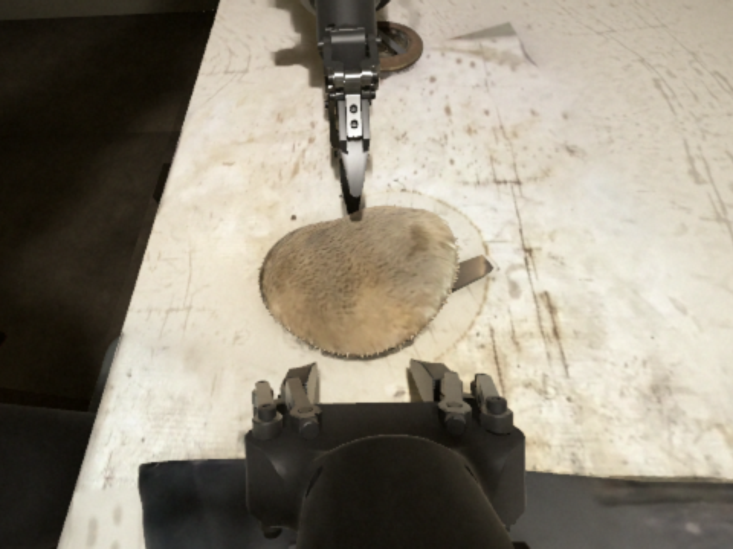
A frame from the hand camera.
Operator: Is pixel (437, 378) nearer the camera than pixel (95, 217), or is it the reverse? Tell me briefly.
Robot: Comparing pixel (437, 378) and pixel (95, 217), the smaller distance from the camera belongs to pixel (437, 378).
Operator: What's the camera depth reading for pixel (434, 260)? Tell me briefly.
Robot: The estimated depth of pixel (434, 260) from the camera is 247 millimetres.
Operator: Which is closest to the camera between pixel (587, 529) and pixel (416, 227)? Tell me briefly.
Robot: Between pixel (587, 529) and pixel (416, 227), the lens is nearest to pixel (587, 529).
